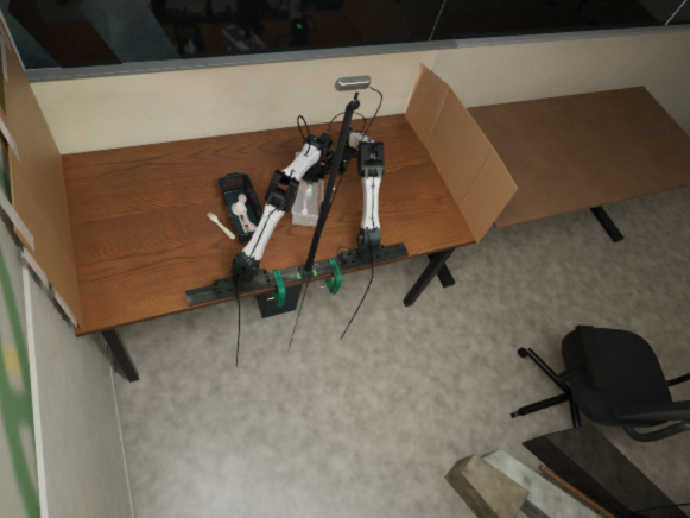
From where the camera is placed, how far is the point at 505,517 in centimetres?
210.1

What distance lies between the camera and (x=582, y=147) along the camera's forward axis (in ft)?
8.720

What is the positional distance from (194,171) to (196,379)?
100.2 centimetres

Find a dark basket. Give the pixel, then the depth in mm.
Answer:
(230, 199), 1989 mm

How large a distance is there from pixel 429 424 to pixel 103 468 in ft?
4.965

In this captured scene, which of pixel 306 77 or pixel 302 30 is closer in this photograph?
pixel 302 30

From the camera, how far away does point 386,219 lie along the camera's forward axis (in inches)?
83.26

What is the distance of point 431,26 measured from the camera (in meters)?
2.121

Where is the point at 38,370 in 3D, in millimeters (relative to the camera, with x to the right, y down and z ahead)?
(-722, 262, 1109)

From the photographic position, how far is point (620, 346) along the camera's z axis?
2.351 metres

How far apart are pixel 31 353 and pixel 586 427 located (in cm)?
238.0

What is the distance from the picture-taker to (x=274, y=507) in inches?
82.78

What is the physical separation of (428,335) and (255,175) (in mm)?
1321

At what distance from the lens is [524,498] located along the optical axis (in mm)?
2160

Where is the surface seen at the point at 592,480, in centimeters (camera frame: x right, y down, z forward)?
(115.5, 103.7, 227.6)

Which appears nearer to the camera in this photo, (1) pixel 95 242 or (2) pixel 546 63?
(1) pixel 95 242

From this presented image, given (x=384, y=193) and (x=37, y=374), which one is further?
(x=384, y=193)

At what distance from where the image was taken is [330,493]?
85.86 inches
